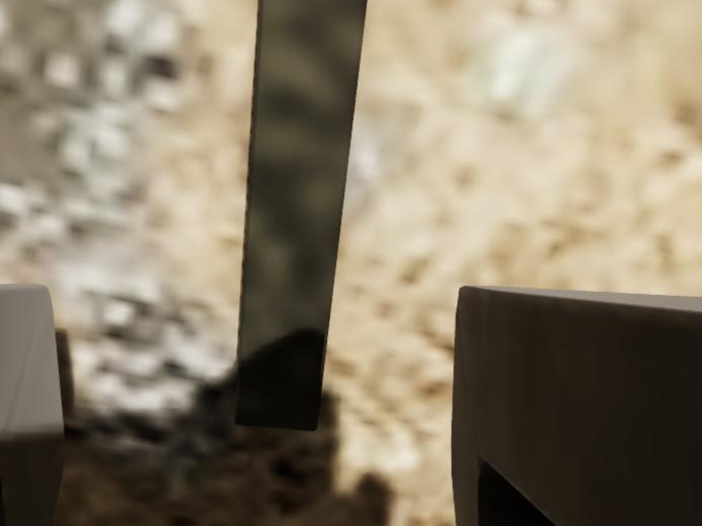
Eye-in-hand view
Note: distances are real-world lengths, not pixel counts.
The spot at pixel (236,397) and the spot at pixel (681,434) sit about 0.117 metres from each other.
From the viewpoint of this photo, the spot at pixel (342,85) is 0.120 metres away.
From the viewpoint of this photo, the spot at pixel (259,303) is 0.138 metres away.
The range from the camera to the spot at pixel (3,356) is 0.068 metres.
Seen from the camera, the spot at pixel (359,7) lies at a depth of 0.115 metres.
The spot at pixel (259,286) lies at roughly 0.136 metres from the camera.
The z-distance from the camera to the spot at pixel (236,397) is 0.147 metres.
